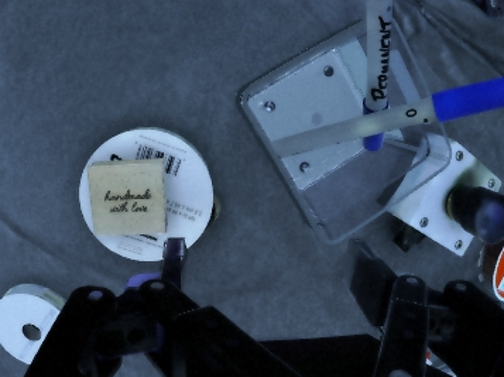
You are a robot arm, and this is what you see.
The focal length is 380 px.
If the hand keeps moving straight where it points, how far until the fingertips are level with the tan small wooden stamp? 8.6 cm
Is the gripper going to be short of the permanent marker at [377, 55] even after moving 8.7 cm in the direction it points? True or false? false
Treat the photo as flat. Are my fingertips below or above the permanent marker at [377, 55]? below
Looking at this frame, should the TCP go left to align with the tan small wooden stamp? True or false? true
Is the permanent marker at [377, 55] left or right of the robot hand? right
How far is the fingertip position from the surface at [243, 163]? 13.5 cm
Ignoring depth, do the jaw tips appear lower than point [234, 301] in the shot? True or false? false
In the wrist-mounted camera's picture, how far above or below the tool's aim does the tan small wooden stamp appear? 0.6 cm up
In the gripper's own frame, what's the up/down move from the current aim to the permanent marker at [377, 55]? 9.4 cm up
